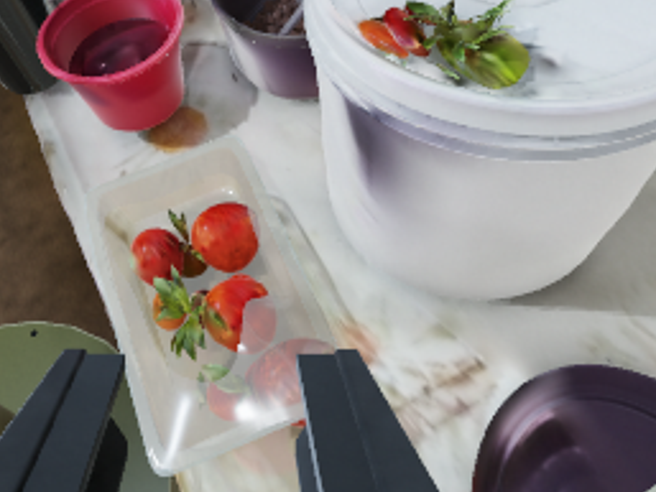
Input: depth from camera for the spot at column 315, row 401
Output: Roughly 120 millimetres from the viewpoint.
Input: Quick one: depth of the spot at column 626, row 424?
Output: It's about 372 millimetres away.
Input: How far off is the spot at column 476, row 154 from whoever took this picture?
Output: Roughly 268 millimetres from the viewpoint.
